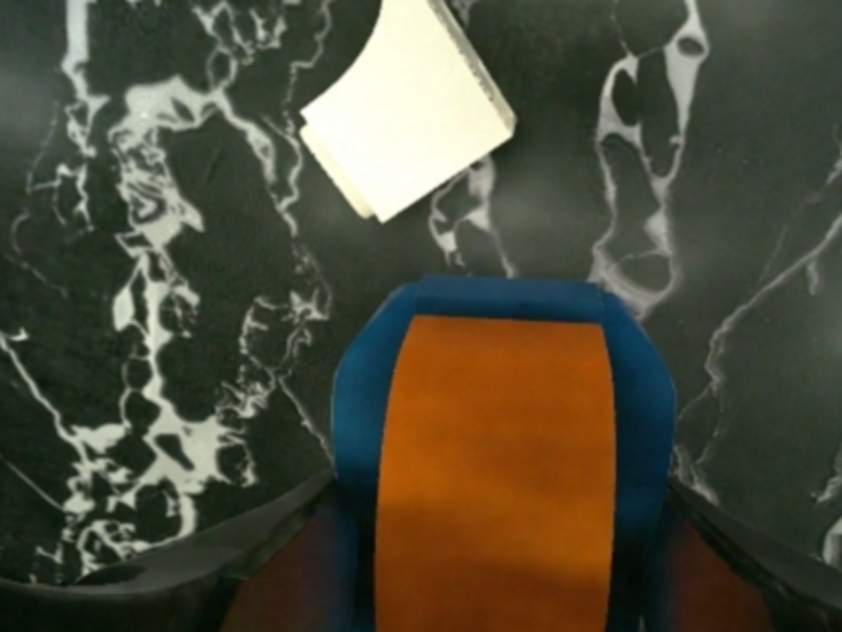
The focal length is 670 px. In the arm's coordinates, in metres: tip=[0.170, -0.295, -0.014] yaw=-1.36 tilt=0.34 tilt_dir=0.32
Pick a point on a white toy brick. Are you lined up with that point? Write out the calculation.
White toy brick: at (382, 106)
Going straight down, the gripper lands at: (514, 309)
Gap right in the picture ~ -0.030 m
Gap up in the picture ~ 0.064 m
Picture right, in the arm's axes = (cos(yaw), sin(yaw)) = (cos(-1.36), sin(-1.36)) = (0.209, -0.978)
Picture up, in the arm's axes = (-sin(yaw), cos(yaw)) = (0.978, 0.209)
Move = gap right * picture right + gap up * picture up = -0.030 * (0.209, -0.978) + 0.064 * (0.978, 0.209) = (0.056, 0.043) m
Target = tip + move = (0.170, -0.295) + (0.056, 0.043) = (0.226, -0.252) m
Distance to move = sqrt(0.056**2 + 0.043**2) = 0.071 m
Lined up (within 0.02 m)? 0.071 >= 0.02, so no
